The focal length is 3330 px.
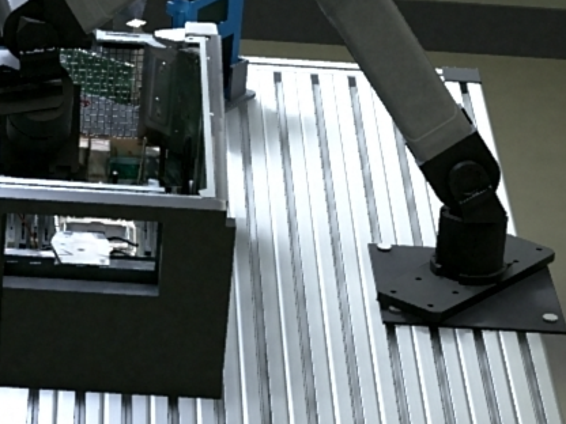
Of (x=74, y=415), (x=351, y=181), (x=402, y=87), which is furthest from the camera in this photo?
(x=351, y=181)

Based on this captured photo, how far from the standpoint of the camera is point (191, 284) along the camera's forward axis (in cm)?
273.3

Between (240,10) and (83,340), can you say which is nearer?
(83,340)

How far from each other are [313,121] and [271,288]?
1.396 feet

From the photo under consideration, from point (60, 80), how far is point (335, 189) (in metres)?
0.452

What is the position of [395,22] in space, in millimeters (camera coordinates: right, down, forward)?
(97, -165, 2890)

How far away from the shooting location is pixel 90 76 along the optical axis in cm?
312.7

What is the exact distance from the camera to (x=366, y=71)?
290.7 cm

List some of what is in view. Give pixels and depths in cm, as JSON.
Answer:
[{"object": "grey parts holder", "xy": [240, 76], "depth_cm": 340.8}]

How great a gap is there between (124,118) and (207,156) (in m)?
0.466

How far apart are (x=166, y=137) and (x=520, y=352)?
1.398ft

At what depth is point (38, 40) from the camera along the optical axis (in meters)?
2.819

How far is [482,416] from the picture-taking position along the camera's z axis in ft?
9.163

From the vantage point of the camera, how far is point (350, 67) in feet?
11.627

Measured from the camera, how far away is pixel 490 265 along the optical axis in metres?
2.997

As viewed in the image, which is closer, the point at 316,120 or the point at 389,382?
the point at 389,382

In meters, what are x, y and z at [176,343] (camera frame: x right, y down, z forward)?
(-0.088, 0.109, 2.754)

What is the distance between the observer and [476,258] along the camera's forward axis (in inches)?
117.66
